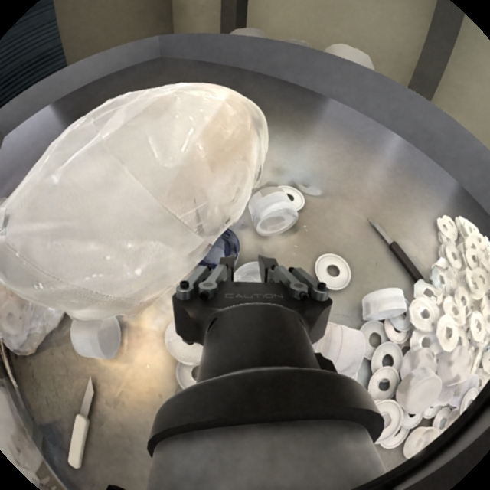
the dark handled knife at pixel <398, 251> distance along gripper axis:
6 centimeters
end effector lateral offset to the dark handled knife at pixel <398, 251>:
25 centimeters right
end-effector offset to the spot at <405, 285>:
25 centimeters right, 6 centimeters down, 2 centimeters forward
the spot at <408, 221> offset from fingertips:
32 centimeters right, 3 centimeters up, 12 centimeters forward
